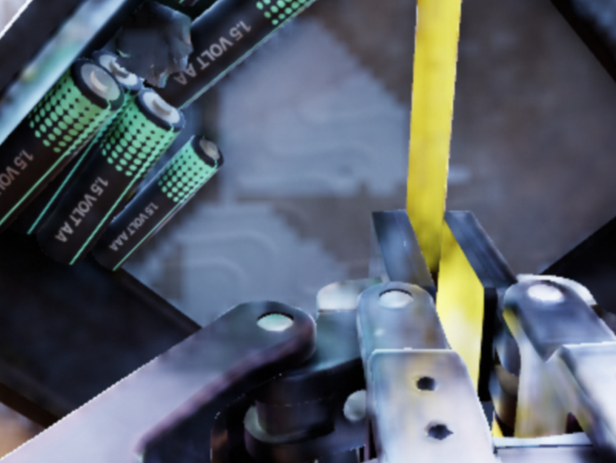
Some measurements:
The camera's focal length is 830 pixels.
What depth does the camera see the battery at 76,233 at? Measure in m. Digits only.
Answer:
0.219
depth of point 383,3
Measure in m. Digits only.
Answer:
0.205
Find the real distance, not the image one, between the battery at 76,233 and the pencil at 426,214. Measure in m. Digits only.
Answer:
0.104
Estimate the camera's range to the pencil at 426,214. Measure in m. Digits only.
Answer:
0.158
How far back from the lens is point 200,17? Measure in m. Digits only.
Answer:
0.197
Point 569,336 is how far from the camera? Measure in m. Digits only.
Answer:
0.111
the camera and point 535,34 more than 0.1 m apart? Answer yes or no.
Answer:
Yes.
